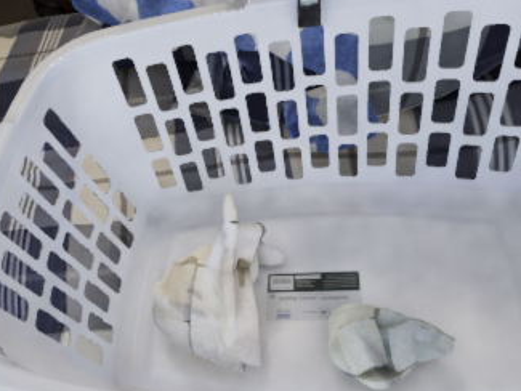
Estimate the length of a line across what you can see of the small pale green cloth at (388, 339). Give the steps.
Physical span ≈ 7.5 cm
Edges: (372, 387), (398, 312)
Apparent span = sqrt((398 - 372)^2 + (387 - 312)^2) = 79 px
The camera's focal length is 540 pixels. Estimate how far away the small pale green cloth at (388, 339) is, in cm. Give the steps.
Distance from the camera = focal length * physical span / apparent span = 540 * 7.5 / 79 = 51.3 cm
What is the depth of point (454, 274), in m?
0.594
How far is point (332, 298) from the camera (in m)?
0.613
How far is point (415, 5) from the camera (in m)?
0.502
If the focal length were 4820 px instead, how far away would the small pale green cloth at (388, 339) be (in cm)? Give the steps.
Distance from the camera = focal length * physical span / apparent span = 4820 * 7.5 / 79 = 457.6 cm
